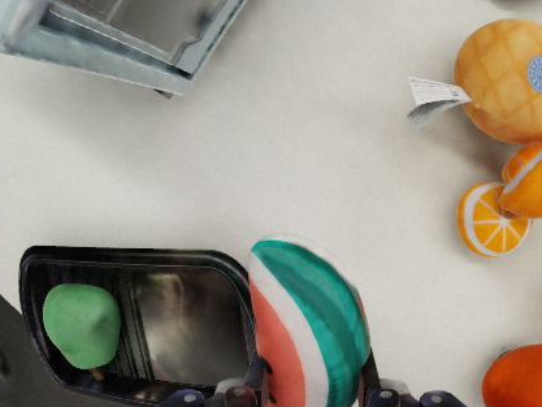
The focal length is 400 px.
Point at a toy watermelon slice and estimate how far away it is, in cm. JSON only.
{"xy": [324, 358], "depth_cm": 15.1}
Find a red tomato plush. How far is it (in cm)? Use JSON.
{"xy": [519, 379], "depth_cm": 24.8}
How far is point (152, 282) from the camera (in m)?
0.316
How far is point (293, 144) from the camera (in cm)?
29.1
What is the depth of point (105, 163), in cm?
30.5
